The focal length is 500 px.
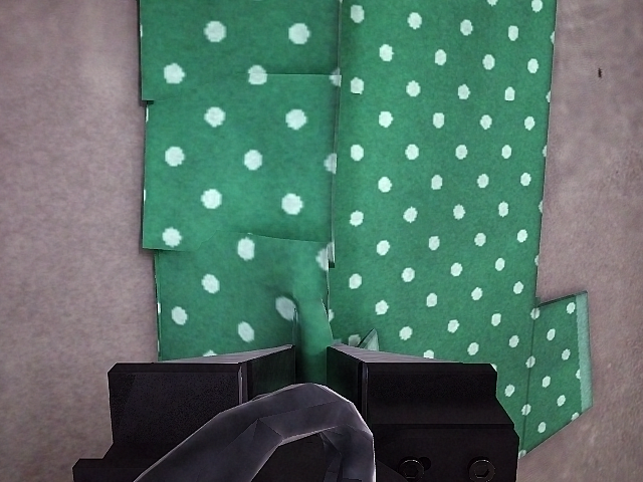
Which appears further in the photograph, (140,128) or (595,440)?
(595,440)

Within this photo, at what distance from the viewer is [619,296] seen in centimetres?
39.2

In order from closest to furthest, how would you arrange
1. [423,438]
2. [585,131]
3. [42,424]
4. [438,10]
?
[423,438] < [42,424] < [438,10] < [585,131]

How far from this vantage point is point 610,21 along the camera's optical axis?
1.115 feet

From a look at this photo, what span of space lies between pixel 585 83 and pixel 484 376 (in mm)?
303

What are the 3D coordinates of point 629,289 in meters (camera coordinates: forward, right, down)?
(0.396, 0.245, 0.039)

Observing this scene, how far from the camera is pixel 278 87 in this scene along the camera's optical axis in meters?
0.211

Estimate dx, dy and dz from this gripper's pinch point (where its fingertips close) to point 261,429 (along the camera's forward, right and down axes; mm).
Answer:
(-152, 0, -28)

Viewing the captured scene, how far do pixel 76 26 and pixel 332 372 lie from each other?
176 millimetres

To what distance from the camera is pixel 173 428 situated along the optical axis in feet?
0.369

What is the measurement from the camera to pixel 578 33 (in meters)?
0.329

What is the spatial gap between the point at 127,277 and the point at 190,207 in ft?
0.157

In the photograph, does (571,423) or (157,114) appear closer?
(157,114)

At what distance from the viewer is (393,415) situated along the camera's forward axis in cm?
10.4

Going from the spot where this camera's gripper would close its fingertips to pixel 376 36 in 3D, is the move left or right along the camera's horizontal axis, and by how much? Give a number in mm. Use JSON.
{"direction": "right", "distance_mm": 33}

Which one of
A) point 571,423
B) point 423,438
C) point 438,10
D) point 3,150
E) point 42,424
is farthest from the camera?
point 571,423

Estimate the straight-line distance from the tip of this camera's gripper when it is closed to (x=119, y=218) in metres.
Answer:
0.110

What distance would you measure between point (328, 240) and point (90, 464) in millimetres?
126

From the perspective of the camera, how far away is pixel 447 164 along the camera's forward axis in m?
0.295

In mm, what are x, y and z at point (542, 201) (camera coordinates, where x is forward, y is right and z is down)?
(333, 148, -27)

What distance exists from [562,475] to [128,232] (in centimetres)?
38.0

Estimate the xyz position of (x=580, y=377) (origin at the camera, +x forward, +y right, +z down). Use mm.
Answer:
(379, 198, 104)

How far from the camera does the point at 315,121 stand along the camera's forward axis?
209 mm

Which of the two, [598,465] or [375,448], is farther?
[598,465]

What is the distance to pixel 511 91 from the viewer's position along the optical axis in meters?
0.307

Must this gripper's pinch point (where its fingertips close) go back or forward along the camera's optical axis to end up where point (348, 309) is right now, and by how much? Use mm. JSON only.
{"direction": "forward", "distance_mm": 92}

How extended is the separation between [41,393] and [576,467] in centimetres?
39.5
